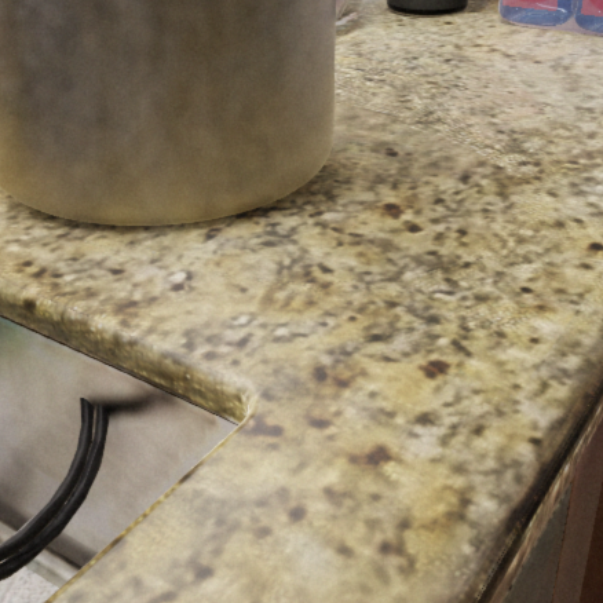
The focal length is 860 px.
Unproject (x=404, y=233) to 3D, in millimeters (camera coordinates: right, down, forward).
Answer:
(46, -31, 383)

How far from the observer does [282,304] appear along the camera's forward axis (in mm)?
331

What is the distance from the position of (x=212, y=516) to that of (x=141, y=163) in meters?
0.180

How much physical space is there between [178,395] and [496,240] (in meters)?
0.157

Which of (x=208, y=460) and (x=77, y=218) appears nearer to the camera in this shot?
(x=208, y=460)

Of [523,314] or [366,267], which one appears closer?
[523,314]

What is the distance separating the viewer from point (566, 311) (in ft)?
1.065

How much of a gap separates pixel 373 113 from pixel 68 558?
1.002ft

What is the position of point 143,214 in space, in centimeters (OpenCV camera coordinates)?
(-7.0, -3.9, 37.8)

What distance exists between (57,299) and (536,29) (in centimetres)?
52.5

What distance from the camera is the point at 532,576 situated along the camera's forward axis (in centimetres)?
38.9

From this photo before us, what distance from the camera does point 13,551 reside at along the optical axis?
0.873 ft

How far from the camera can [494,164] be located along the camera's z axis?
0.452m

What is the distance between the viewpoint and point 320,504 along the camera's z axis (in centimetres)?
24.0

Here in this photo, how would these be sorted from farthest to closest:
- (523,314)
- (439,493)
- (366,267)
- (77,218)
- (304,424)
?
(77,218) > (366,267) > (523,314) > (304,424) > (439,493)

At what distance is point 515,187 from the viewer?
0.425 m

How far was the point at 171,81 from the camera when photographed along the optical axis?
0.349 meters
